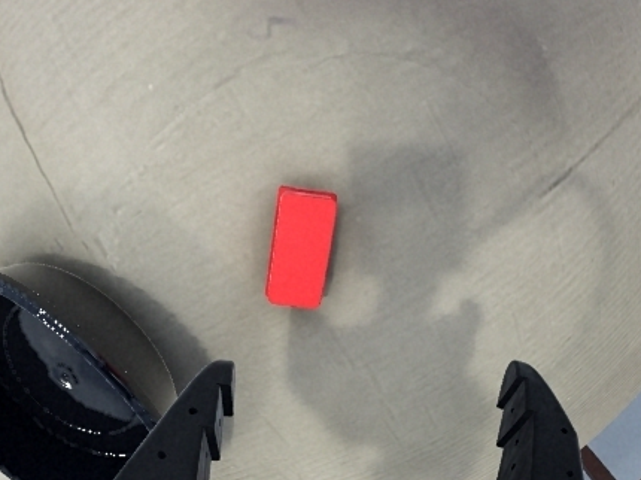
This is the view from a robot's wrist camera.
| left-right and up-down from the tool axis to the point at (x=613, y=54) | right by 6.7 inches; up by 3.6 inches |
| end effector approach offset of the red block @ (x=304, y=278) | 1.6 inches |
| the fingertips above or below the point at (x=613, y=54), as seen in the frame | below |
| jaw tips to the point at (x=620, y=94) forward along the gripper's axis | 2.6 inches |
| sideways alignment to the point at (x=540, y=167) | right by 4.2 inches |
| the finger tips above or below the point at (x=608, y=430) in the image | above |
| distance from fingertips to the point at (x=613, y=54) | 8.1 inches |
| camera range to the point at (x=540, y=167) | 4.4 inches |
